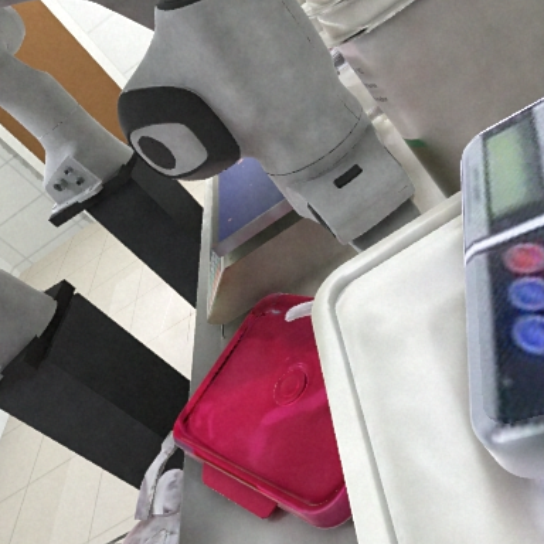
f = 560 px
Input: The point at <415, 473>: more than 0.1 m from the lens or not?
Output: Yes.
Input: Where along the depth axis is the point at <397, 371>, counting from the camera in metres?
Output: Estimated at 0.219 m.
Input: What distance separates the point at <139, 531> from the camera in metres?
Output: That's 0.723 m.
Input: the point at <342, 58> further from lens than the point at <360, 111>
Output: Yes.
Input: Guess how far the point at <267, 407> is from the lens. Report lengths in metres.
Output: Roughly 0.598 m.
Input: Give the depth of the point at <43, 390> relative to the camera. Report lengths in metres.
Output: Somewhere near 0.867 m.
